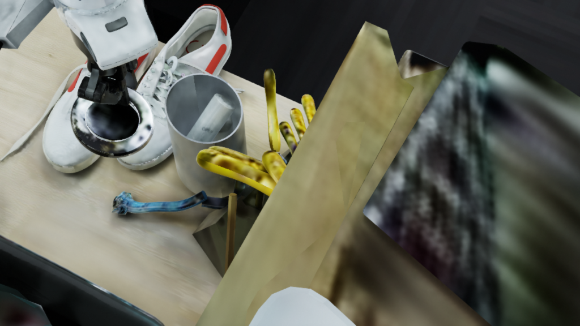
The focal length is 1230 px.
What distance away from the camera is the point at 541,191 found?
1210 millimetres

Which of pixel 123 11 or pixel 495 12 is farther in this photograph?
pixel 495 12

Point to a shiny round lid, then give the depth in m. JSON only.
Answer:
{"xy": [118, 115], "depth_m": 1.406}

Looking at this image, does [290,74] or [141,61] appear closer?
[141,61]

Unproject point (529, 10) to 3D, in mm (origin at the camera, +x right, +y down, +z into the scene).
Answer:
(534, -340, 2745)

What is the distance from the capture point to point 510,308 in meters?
1.154

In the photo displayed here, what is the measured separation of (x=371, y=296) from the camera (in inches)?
45.94

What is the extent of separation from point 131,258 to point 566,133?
587 millimetres

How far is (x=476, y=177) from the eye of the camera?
1217mm

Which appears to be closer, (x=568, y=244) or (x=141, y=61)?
(x=568, y=244)

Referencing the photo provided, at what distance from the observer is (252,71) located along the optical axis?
8.789 ft

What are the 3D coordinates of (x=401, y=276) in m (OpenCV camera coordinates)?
(0.107, 0.108, 1.176)

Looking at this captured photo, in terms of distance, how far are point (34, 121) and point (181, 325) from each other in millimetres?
353

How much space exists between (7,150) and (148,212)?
0.218 meters

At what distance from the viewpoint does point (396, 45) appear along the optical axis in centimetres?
270.6

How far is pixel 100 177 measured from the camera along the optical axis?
5.247 ft

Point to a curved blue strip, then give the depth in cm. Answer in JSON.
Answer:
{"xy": [127, 200], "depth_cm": 156.2}

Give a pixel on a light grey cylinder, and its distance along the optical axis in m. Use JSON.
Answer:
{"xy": [212, 115], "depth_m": 1.486}

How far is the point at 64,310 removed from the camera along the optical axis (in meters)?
1.466

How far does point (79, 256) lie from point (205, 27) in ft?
1.181

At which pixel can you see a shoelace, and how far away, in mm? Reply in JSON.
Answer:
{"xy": [24, 139], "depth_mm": 1617}
